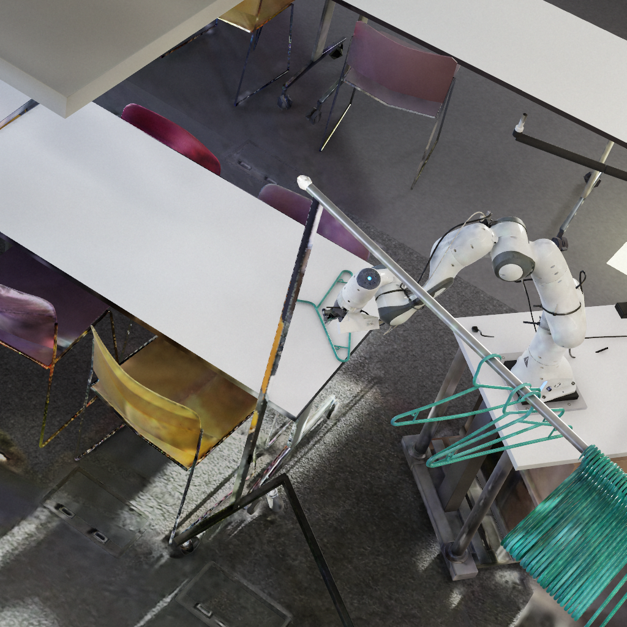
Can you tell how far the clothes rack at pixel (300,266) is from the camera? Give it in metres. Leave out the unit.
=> 3.30
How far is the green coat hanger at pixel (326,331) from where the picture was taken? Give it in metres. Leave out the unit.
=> 3.99
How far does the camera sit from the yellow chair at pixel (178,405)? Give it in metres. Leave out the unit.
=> 3.65
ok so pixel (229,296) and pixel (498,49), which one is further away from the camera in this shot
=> pixel (498,49)
